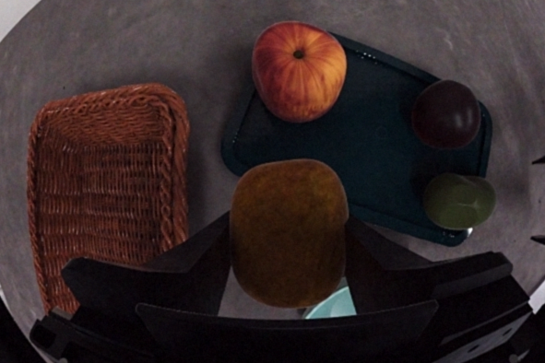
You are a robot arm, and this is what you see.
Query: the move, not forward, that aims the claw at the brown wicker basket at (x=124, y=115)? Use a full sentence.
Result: Lining the jaws up with the brown wicker basket at (x=124, y=115) requires a translation of 5.3 in left and 1.7 in up.
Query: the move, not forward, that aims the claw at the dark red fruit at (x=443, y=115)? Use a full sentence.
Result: Lining the jaws up with the dark red fruit at (x=443, y=115) requires a translation of 4.8 in right and 1.8 in up.
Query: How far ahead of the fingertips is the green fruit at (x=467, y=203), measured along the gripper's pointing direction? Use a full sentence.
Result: Counting only the direction the gripper points, the green fruit at (x=467, y=203) is ahead of the jaw tips by 1.2 in.
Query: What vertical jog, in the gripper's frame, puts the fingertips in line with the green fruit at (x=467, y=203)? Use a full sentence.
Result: The up/down move of the end effector in its own frame that lines it up with the green fruit at (x=467, y=203) is 0.6 in down.
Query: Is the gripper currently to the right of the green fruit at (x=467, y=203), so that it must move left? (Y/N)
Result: N
